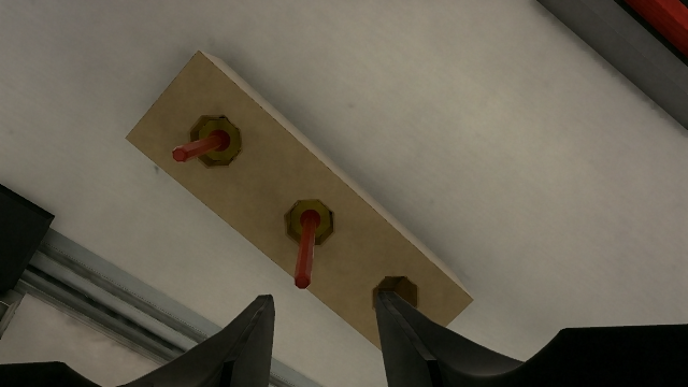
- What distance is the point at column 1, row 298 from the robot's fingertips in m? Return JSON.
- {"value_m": 0.229}
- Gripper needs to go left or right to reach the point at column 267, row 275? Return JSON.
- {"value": "left"}
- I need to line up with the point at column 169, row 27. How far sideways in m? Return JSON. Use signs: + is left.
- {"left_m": 0.084}
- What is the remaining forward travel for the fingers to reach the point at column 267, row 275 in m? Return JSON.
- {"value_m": 0.085}
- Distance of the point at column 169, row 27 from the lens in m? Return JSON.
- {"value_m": 0.238}
